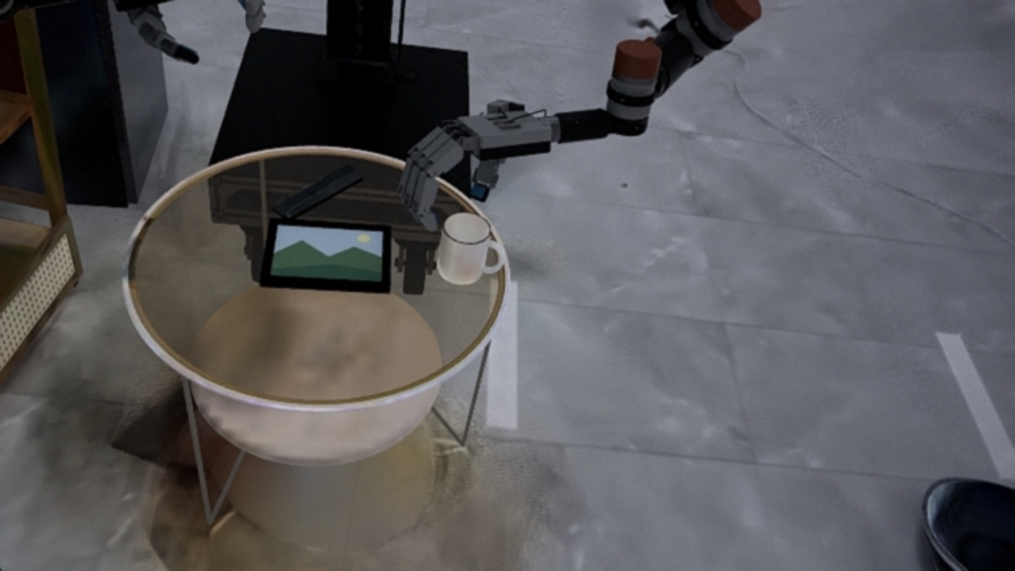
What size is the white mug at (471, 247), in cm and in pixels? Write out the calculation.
Real size ≈ 11.4 cm
Opposite edges: (471, 213), (471, 282)
Size in pixels = 282 - 213 = 69 px
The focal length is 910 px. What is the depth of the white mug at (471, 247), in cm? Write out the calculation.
Depth = focal length · real size / size in pixels = 910 · 11.4 / 69 = 150.3 cm
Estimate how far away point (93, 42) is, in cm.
185.6
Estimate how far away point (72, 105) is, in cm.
195.4
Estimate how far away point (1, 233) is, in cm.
187.6
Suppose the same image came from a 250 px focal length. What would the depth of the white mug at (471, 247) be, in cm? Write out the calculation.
Depth = focal length · real size / size in pixels = 250 · 11.4 / 69 = 41.3 cm
